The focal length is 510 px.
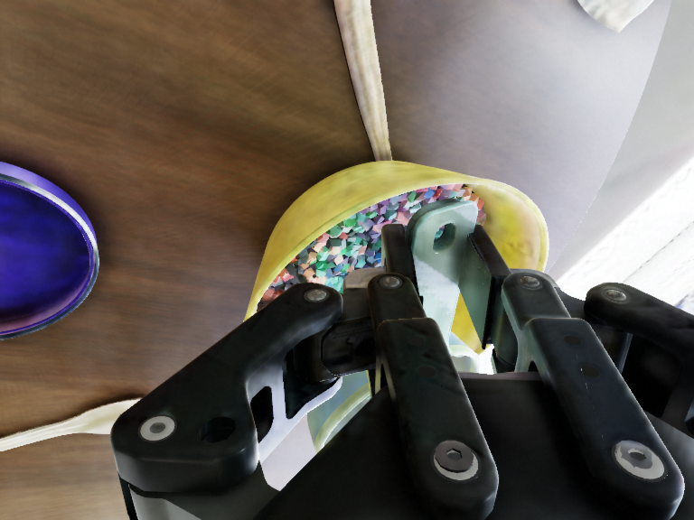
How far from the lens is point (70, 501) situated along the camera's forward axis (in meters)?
0.40

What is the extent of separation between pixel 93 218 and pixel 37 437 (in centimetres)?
18.0

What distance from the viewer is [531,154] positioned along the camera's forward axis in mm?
324

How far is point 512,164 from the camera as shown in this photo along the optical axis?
324 millimetres

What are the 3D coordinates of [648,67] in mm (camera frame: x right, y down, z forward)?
(183, -117, 310)

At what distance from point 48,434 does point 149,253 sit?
0.16m

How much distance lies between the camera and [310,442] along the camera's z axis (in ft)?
1.57

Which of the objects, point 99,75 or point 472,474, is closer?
point 472,474

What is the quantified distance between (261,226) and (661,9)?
253 mm

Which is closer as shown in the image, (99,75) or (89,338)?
(99,75)

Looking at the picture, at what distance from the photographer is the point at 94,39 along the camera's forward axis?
194 millimetres

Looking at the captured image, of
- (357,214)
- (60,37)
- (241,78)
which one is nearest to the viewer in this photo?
(60,37)

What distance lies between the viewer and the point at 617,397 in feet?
0.27

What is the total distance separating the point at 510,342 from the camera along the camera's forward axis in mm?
127

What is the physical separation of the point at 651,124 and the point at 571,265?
9.60 inches

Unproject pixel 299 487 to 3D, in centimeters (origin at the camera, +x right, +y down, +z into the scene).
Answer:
(-0.7, 3.4, 7.5)

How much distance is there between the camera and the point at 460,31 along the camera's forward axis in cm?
24.8
